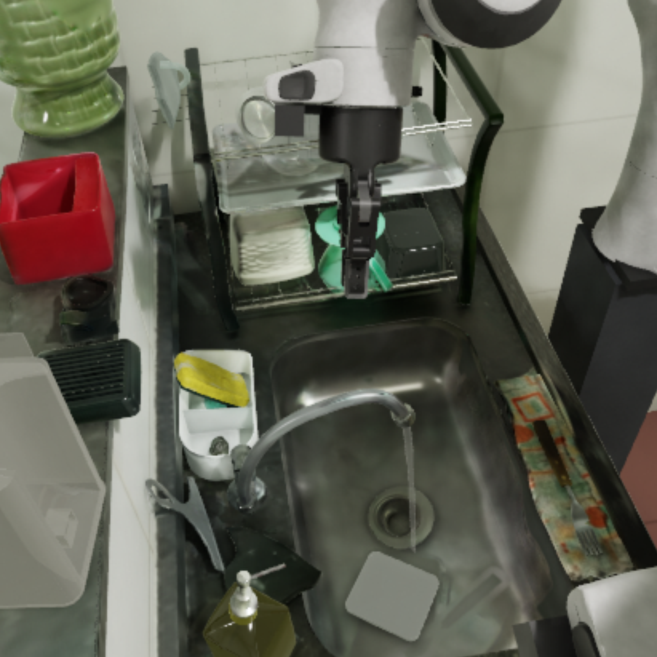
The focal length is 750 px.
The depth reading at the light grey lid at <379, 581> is 104.0 centimeters.
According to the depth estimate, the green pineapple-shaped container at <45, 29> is 92.6 centimeters from the camera.
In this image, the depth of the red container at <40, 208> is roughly 89.7 centimeters.
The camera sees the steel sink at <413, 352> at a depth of 125.6 centimeters.
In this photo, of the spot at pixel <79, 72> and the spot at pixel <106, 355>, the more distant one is the spot at pixel <79, 72>.
